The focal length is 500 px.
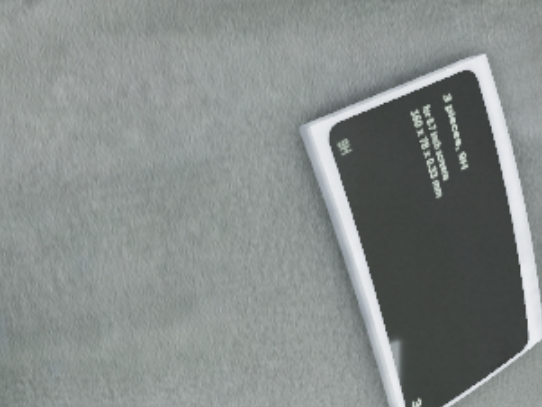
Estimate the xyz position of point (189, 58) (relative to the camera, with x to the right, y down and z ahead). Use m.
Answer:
(-0.037, -0.068, 0.225)

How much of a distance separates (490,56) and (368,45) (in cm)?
8.9

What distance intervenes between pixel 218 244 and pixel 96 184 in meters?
0.07

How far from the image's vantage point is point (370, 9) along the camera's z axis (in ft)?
0.82

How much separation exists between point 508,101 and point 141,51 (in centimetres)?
22.2

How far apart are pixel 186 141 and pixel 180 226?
4.0cm

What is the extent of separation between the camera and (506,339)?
0.959 feet

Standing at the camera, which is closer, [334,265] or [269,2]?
[269,2]

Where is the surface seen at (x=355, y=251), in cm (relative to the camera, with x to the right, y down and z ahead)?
(4.2, 2.4, 24.8)

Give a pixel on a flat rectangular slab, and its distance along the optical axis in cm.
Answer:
[407, 247], 25.7 cm

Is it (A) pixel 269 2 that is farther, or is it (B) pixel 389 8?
(B) pixel 389 8

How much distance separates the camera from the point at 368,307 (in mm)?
257

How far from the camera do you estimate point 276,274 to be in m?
0.25

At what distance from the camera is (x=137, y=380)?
9.38 inches

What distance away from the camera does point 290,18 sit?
0.24 metres

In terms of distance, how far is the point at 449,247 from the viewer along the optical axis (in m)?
0.27

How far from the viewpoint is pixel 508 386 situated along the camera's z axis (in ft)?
1.06
